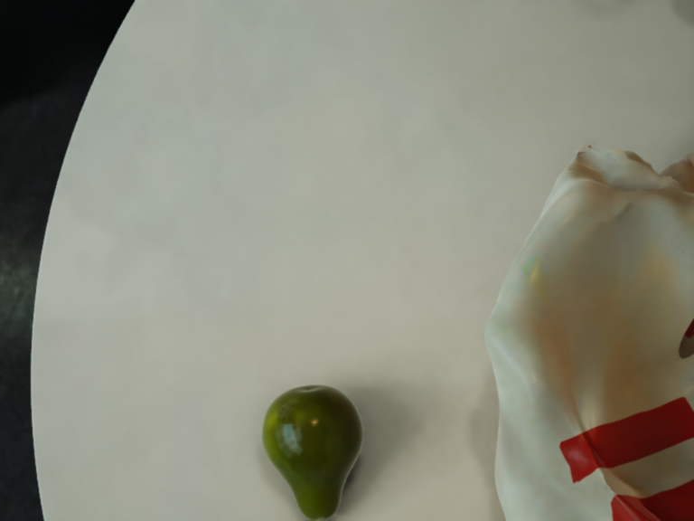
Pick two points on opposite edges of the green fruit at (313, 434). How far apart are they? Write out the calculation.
Physical size ≈ 6.8 cm
Edge pixels: (286, 391), (344, 484)
Size in pixels = √((344 − 286)² + (484 − 391)²) = 110 px
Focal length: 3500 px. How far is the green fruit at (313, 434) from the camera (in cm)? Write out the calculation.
Depth = focal length × physical size ÷ size in pixels = 3500 × 6.8 ÷ 110 = 216.4 cm
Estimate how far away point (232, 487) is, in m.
2.201
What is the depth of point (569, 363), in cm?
206.6
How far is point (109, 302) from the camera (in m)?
2.234
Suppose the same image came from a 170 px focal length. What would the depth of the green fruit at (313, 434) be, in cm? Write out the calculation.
Depth = focal length × physical size ÷ size in pixels = 170 × 6.8 ÷ 110 = 10.5 cm
